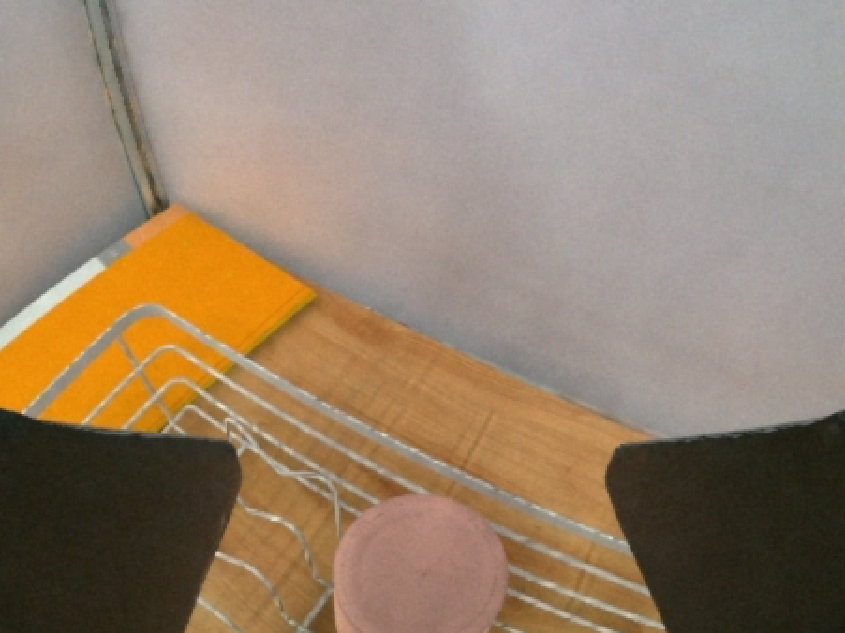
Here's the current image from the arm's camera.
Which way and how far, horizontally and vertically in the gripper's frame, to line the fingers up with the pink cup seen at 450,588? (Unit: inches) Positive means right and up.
0.4, -3.1
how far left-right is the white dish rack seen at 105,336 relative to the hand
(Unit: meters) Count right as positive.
-0.196
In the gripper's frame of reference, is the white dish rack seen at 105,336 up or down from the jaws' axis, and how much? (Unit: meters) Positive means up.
-0.064
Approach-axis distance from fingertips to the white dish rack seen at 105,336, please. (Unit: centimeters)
16.0
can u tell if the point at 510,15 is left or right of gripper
right
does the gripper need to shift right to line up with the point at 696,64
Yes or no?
Yes.
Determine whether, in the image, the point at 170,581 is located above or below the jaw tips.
Below.
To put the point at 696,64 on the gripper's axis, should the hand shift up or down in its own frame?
up
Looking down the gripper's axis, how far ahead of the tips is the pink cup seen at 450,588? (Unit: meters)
0.014
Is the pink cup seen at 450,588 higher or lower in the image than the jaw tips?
Lower.
